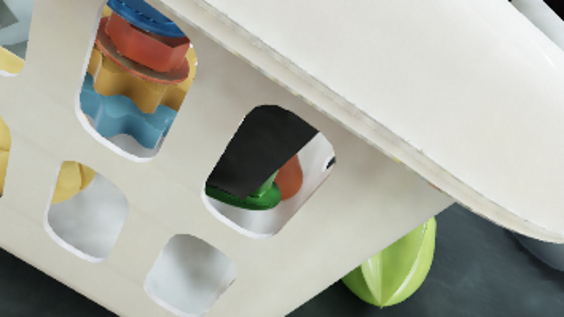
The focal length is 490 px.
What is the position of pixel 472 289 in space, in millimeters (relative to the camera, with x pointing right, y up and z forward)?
(101, -69, 246)

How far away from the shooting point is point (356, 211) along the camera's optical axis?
8.0 centimetres

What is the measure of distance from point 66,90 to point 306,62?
5.0 cm

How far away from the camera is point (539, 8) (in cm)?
13.4

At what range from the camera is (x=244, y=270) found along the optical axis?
0.096 metres

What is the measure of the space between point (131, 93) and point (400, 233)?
0.119 metres

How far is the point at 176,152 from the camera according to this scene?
0.278ft

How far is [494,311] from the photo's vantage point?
0.242 meters

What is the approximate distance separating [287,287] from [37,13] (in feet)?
0.209

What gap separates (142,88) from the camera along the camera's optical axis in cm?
17.2

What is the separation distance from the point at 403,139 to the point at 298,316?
0.129 m

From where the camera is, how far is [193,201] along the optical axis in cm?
9.0

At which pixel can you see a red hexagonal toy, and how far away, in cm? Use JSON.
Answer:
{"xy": [158, 66], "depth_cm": 17.4}

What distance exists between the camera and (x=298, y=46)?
2.02 inches

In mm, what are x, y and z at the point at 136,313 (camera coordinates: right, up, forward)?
(-36, -39, 118)
